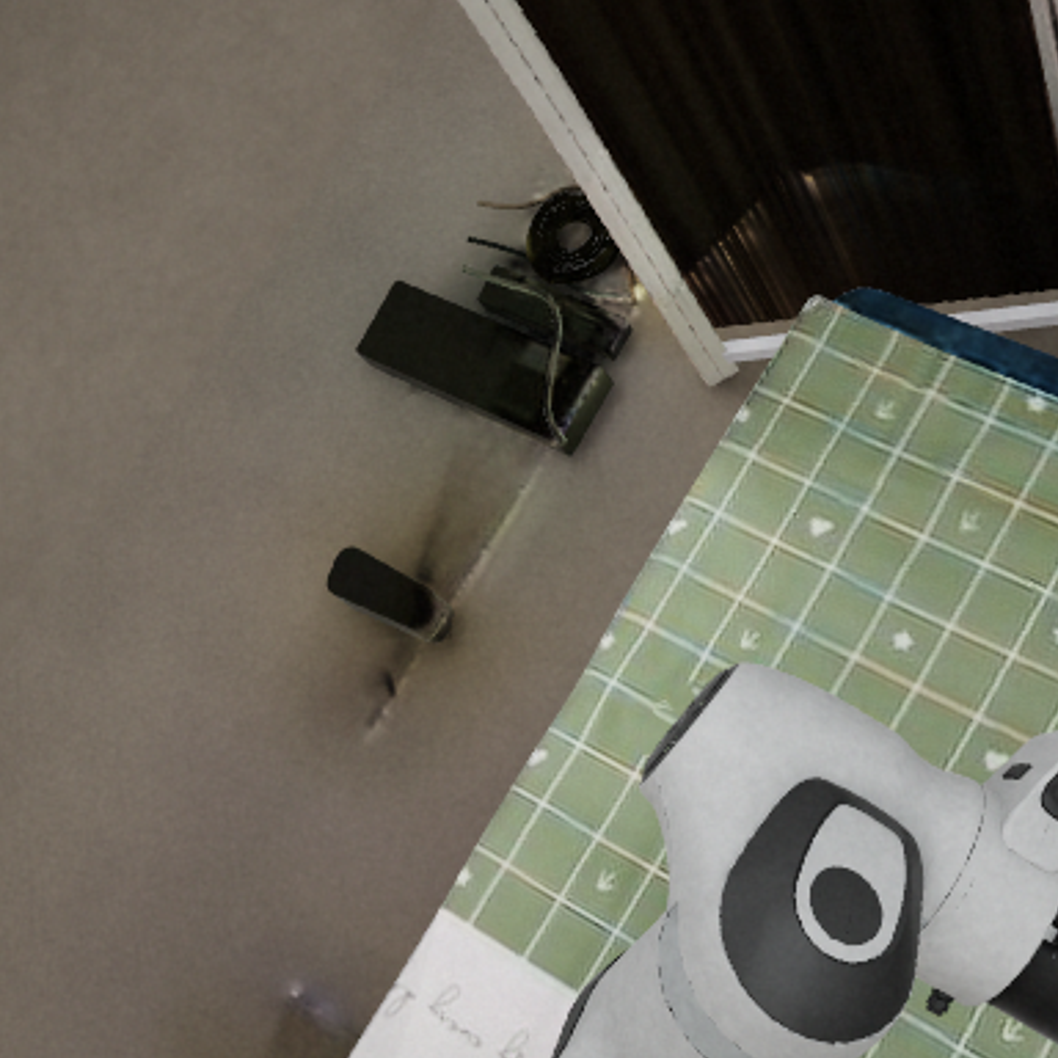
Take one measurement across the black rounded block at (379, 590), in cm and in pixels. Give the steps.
Actual size: about 17.0 cm
Edges: (333, 567), (451, 626)
Size in the image = sqrt((451 - 333)^2 + (626 - 567)^2) = 132 px
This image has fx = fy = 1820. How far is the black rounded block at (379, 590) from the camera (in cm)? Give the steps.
Distance from the camera = focal length * actual size / size in the image = 1820 * 17.0 / 132 = 234.4 cm
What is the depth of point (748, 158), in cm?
184.4
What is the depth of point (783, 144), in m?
1.822
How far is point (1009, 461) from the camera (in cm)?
130.2
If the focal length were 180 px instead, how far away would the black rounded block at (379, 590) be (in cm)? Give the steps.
Distance from the camera = focal length * actual size / size in the image = 180 * 17.0 / 132 = 23.2 cm
